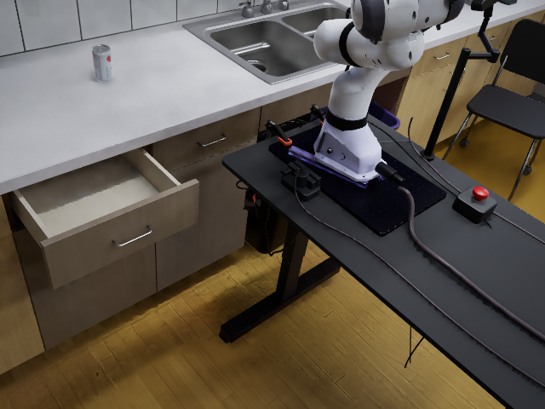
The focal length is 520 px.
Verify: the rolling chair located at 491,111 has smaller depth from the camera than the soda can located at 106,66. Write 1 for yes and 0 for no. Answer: 0
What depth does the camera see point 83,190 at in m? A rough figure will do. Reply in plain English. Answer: Roughly 1.5 metres from the viewpoint.
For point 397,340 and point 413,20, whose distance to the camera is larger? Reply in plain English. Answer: Point 397,340 is the farther one.
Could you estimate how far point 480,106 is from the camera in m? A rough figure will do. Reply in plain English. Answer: Its depth is about 2.8 metres.
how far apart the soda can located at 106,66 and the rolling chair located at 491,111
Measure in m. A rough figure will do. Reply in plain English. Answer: Straight line: 2.0 metres.
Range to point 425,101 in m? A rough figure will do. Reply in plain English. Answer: That's 2.7 metres.
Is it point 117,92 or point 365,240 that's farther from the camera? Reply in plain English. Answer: My answer is point 117,92.
